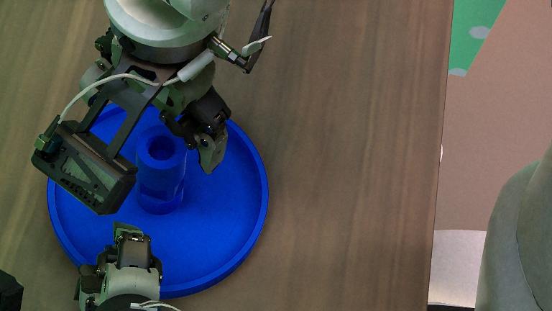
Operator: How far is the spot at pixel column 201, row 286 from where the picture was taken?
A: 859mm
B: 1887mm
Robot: A
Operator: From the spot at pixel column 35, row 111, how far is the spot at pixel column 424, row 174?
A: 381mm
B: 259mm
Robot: A
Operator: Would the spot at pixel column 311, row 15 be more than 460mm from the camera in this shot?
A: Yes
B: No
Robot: A
